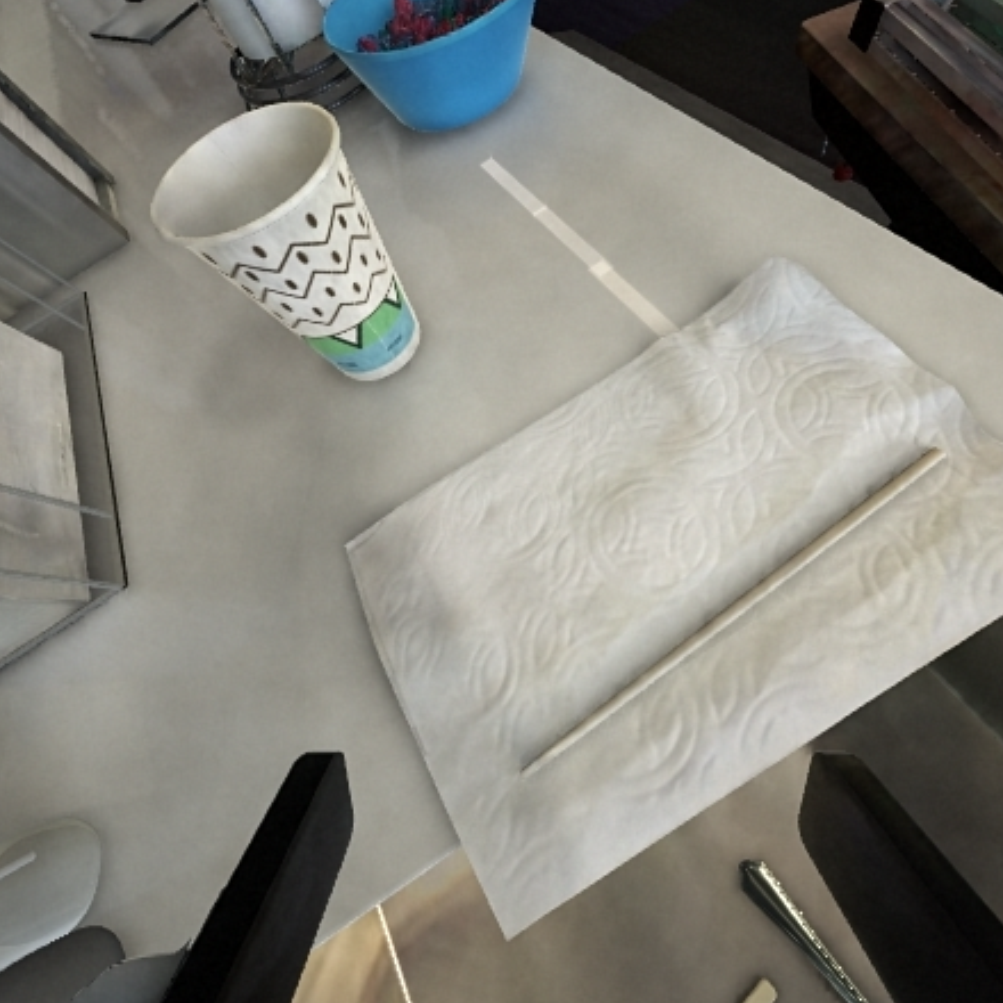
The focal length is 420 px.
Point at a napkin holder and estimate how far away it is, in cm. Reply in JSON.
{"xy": [21, 199], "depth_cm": 34.4}
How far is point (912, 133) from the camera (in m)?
0.421
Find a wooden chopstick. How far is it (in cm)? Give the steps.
Location: (675, 659)
Endpoints: (522, 775), (941, 449)
Apparent span = √((941 - 522)² + (775 - 449)²) = 531 px
True span ≈ 22.2 cm
Depth = focal length × true span / apparent span = 420 × 22.2 / 531 = 17.6 cm
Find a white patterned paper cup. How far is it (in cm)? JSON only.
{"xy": [267, 229], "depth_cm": 16.7}
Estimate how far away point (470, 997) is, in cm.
28.0
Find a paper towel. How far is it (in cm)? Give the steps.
Location: (650, 507)
Endpoints: (417, 740), (957, 394)
Apparent span = √((957 - 417)² + (740 - 394)²) = 641 px
True span ≈ 28.4 cm
Depth = focal length × true span / apparent span = 420 × 28.4 / 641 = 18.6 cm
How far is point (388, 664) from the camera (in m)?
0.195
